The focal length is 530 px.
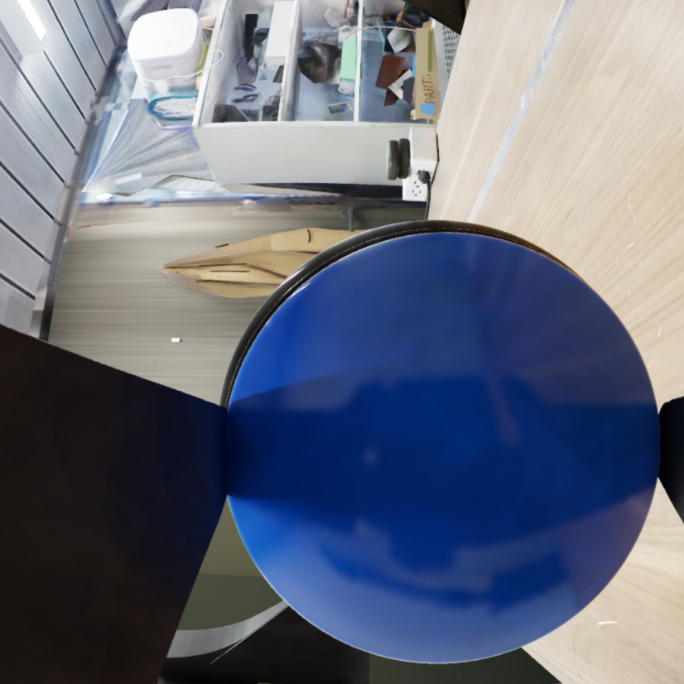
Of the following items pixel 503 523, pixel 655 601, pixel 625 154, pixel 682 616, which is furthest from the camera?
pixel 625 154

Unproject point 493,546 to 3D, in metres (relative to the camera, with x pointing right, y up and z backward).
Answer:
(0.021, -0.029, -0.068)

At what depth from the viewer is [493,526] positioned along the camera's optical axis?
0.07 m

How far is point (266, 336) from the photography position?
81 millimetres

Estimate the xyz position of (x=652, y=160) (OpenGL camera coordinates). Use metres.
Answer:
(0.152, 0.090, -0.216)

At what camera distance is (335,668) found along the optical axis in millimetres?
198

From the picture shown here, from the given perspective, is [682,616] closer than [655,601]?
Yes

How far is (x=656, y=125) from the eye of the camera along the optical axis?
20.9 centimetres

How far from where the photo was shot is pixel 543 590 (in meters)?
0.07

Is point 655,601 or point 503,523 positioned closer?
point 503,523

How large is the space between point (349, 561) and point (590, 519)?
0.04 metres

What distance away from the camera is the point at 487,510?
68mm

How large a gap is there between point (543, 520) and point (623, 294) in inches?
9.09

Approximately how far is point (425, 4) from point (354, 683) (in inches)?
34.86

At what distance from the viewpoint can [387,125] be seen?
188.1 cm

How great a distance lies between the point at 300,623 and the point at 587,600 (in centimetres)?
14.7

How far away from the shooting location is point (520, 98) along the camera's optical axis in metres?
0.41
